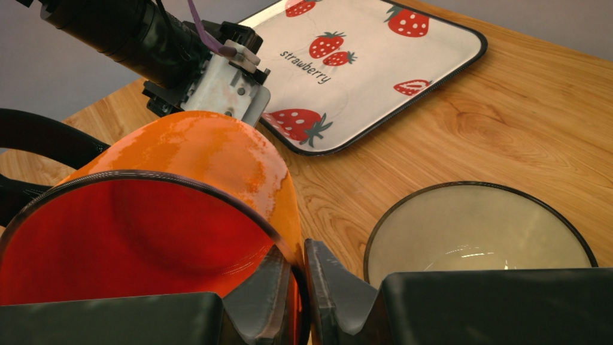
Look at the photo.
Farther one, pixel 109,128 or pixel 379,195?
pixel 109,128
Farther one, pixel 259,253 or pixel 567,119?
pixel 567,119
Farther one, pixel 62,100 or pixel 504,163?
pixel 62,100
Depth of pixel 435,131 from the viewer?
~16.7 inches
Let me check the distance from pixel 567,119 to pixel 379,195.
~7.5 inches
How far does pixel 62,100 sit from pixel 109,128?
~6.5 inches
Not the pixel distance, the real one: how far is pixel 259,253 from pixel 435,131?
~11.1 inches
